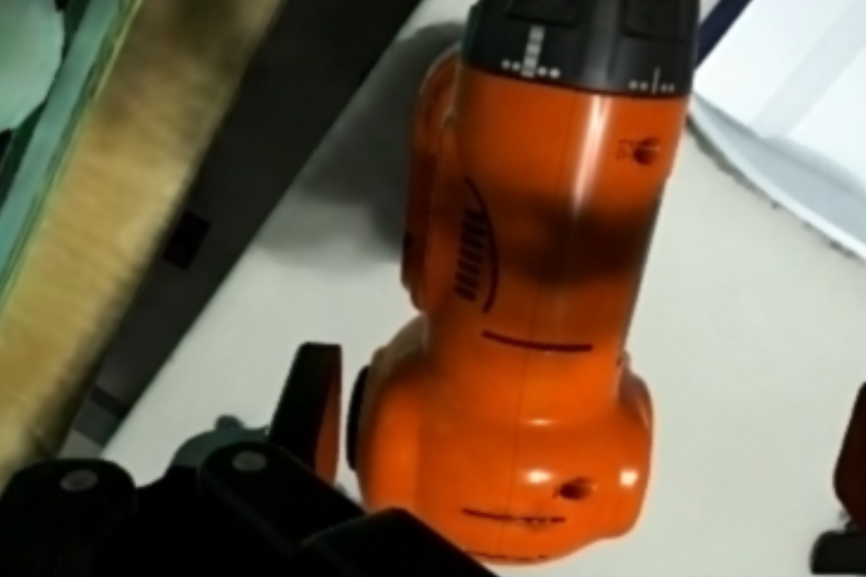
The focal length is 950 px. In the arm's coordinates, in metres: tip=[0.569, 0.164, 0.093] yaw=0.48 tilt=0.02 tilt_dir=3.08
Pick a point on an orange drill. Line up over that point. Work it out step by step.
Orange drill: pixel (613, 15)
Going straight down, the gripper lands at: (565, 319)
Offset right in the image ≈ 0.001 m
Offset up in the image ≈ 0.060 m
Image right, in the arm's axes = (cos(yaw), sin(yaw)) = (cos(0.48), sin(0.48)) = (0.887, 0.462)
Image up, in the arm's axes = (-sin(yaw), cos(yaw)) = (-0.462, 0.887)
Move = offset right · image right + offset up · image up = 0.001 · (0.887, 0.462) + 0.060 · (-0.462, 0.887) = (-0.027, 0.054) m
Target = tip + move = (0.569, 0.164) + (-0.027, 0.054) = (0.542, 0.218) m
Length of the move = √((-0.027)² + 0.054²) = 0.060 m
Already lined up (within 0.02 m)? 0.060 ≥ 0.02, so no
